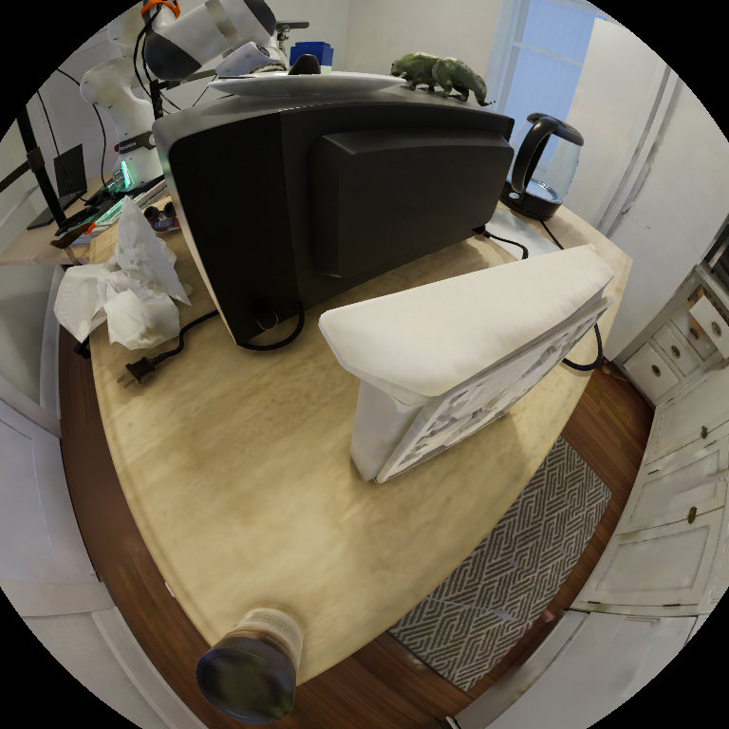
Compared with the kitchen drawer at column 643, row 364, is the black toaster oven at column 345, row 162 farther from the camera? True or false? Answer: false
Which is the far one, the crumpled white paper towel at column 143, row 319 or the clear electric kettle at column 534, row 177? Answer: the clear electric kettle
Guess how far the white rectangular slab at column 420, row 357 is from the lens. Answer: 71 mm
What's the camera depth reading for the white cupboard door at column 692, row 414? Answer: 803 mm
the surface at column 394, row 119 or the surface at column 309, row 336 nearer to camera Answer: the surface at column 394, row 119
